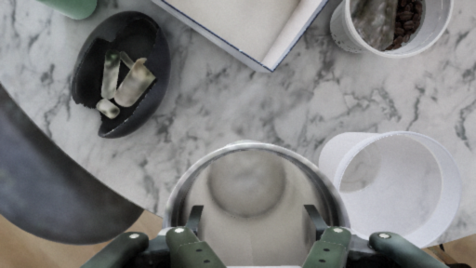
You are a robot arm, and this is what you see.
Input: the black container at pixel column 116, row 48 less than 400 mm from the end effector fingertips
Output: yes
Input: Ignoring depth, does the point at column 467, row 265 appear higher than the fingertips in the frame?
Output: no
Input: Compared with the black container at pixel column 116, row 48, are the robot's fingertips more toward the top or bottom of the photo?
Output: bottom
